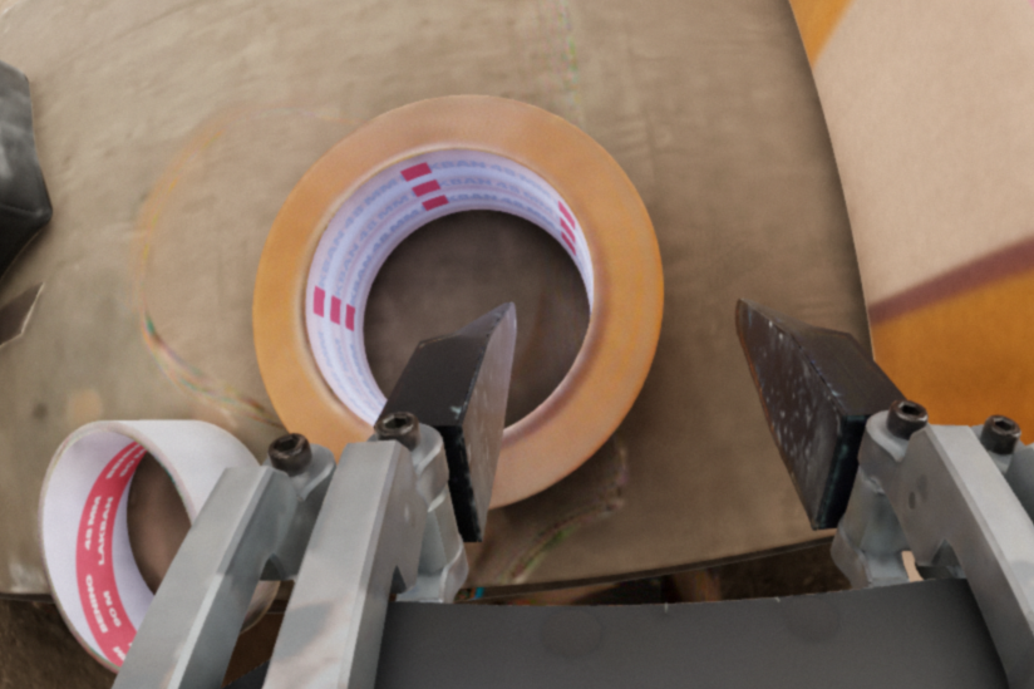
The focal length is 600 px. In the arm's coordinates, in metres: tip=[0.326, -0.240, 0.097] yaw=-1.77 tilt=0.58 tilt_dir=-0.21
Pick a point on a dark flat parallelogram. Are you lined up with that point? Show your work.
Dark flat parallelogram: pixel (14, 313)
Where the gripper would land: (624, 317)
Gap right in the picture ≈ -0.274 m
Gap up in the picture ≈ 0.028 m
Picture right, in the arm's axes = (cos(yaw), sin(yaw)) = (cos(-1.77), sin(-1.77)) = (-0.198, -0.980)
Picture up, in the arm's axes = (-sin(yaw), cos(yaw)) = (0.980, -0.198)
Move = gap right × picture right + gap up × picture up = -0.274 × (-0.198, -0.980) + 0.028 × (0.980, -0.198) = (0.082, 0.263) m
New position = tip + move = (0.326, -0.240) + (0.082, 0.263) = (0.408, 0.023) m
Length of the move = √(0.082² + 0.263²) = 0.275 m
Lined up (within 0.02 m)? 0.275 ≥ 0.02, so no
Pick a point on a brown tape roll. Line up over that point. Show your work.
Brown tape roll: pixel (610, 244)
Where the gripper would land: (624, 317)
Gap right in the picture ≈ -0.003 m
Gap up in the picture ≈ 0.018 m
Picture right, in the arm's axes = (cos(yaw), sin(yaw)) = (cos(-1.77), sin(-1.77)) = (-0.198, -0.980)
Picture up, in the arm's axes = (-sin(yaw), cos(yaw)) = (0.980, -0.198)
Move = gap right × picture right + gap up × picture up = -0.003 × (-0.198, -0.980) + 0.018 × (0.980, -0.198) = (0.018, -0.001) m
New position = tip + move = (0.326, -0.240) + (0.018, -0.001) = (0.344, -0.241) m
Length of the move = √(0.018² + (-0.001)²) = 0.018 m
Lined up to begin with (within 0.02 m)? 0.018 < 0.02, so yes
